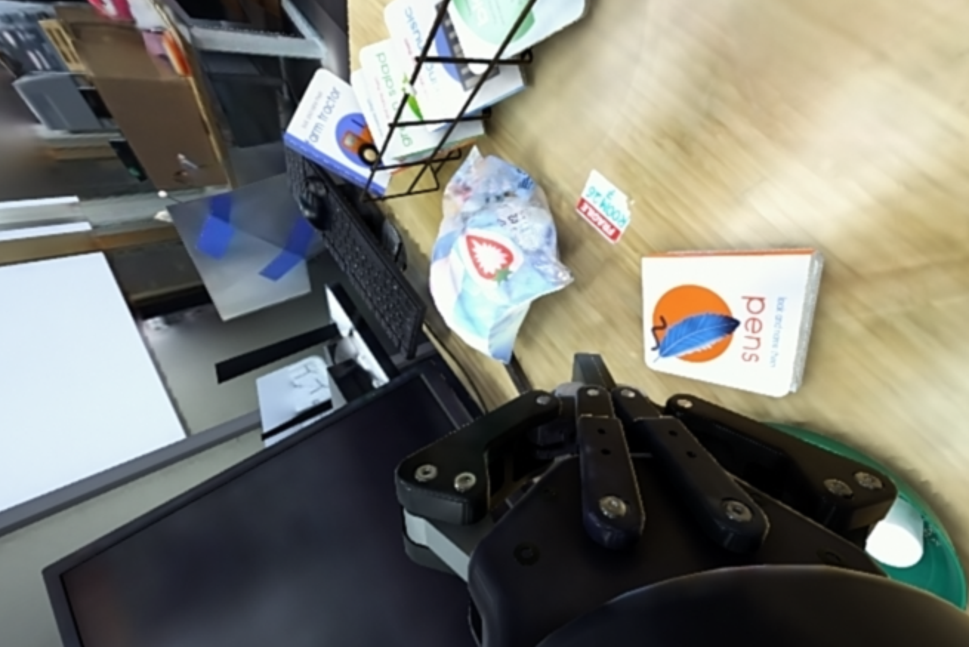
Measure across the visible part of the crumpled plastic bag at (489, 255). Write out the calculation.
Real size ≈ 15.5 cm
Edge pixels: (442, 316), (542, 189)
Apparent size = √((542 - 442)² + (316 - 189)²) = 162 px
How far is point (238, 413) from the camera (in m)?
1.602
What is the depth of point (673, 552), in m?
0.071
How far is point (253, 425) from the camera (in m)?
1.559
